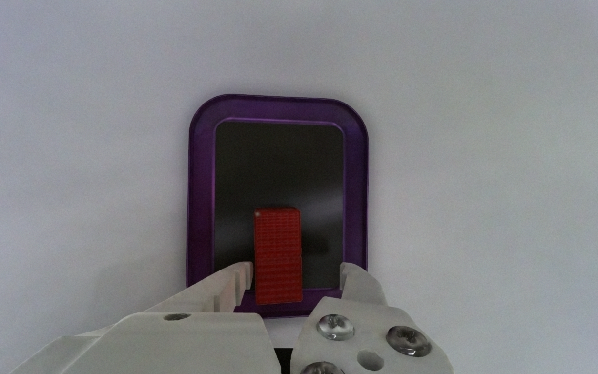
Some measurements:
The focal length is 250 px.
Input: What's the distance to the red block seen at 278,249 from the camera position?
Output: 11.0 centimetres.
Input: What's the distance to the point at 293,119 from the camera position?
Output: 13.2 centimetres.
Input: What's the distance to the point at 107,69 from the camera position?
Output: 12.1 centimetres.
Input: What's the distance to the point at 284,183 from the camera position?
Output: 13.1 centimetres.
Input: What's the distance to the point at 109,189 from the camera position?
Output: 12.1 centimetres.
Input: What's the distance to the point at 388,146 from the camera position?
Output: 14.0 centimetres.
